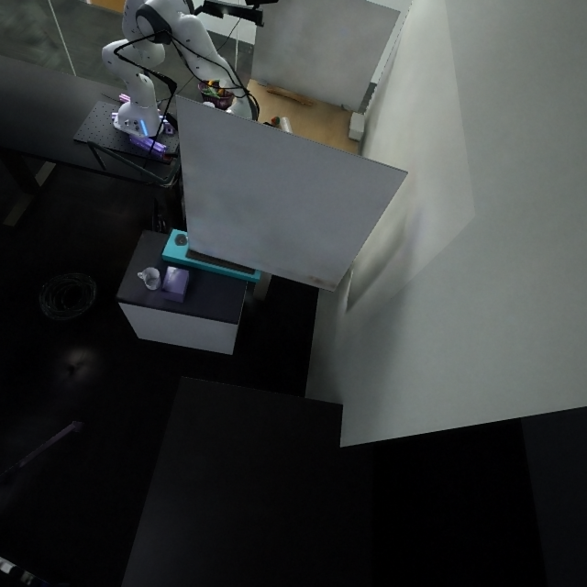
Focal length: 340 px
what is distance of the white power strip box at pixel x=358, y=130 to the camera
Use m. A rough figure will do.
approximately 2.0 m
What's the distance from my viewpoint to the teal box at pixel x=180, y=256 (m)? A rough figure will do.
approximately 1.6 m
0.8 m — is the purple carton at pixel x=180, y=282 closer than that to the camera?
no
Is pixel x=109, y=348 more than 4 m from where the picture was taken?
no
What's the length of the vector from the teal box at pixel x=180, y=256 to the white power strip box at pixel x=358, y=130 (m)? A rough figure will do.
approximately 1.3 m
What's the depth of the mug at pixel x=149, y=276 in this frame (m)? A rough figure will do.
approximately 1.6 m
